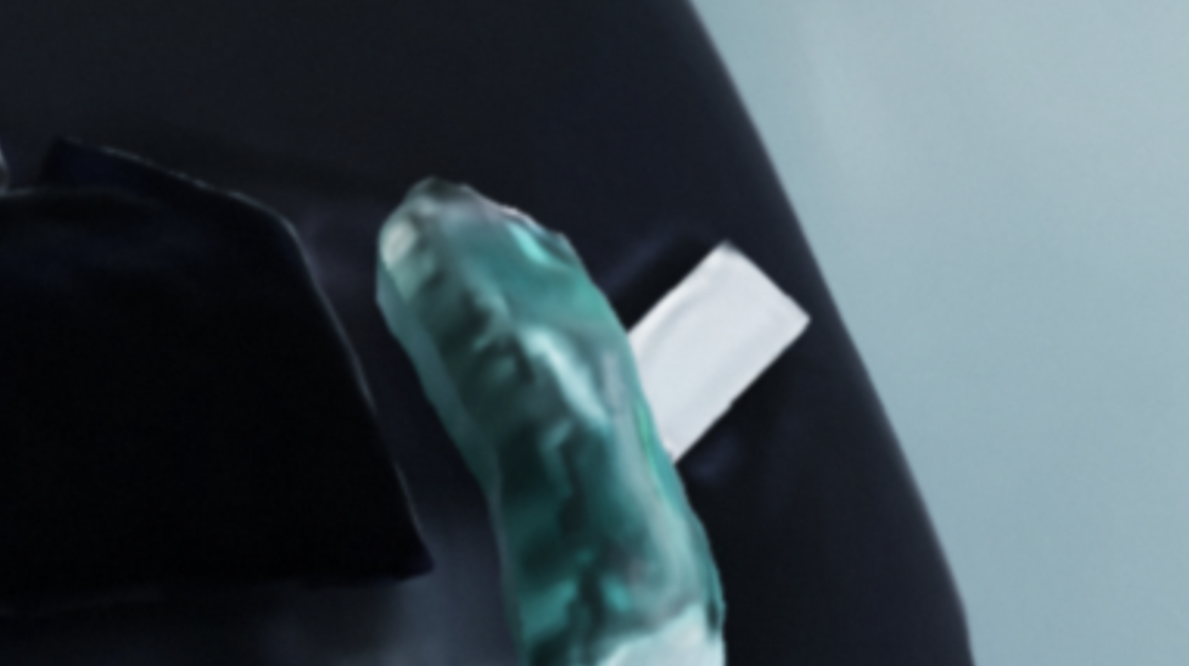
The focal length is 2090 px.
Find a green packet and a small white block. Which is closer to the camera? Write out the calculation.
Green packet: pixel (599, 642), depth ≈ 56.7 cm
Small white block: pixel (680, 368), depth ≈ 67.5 cm
Depths: 56.7 < 67.5
Answer: green packet
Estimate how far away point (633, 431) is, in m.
0.600
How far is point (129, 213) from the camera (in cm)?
63.3
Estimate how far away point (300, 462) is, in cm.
58.8
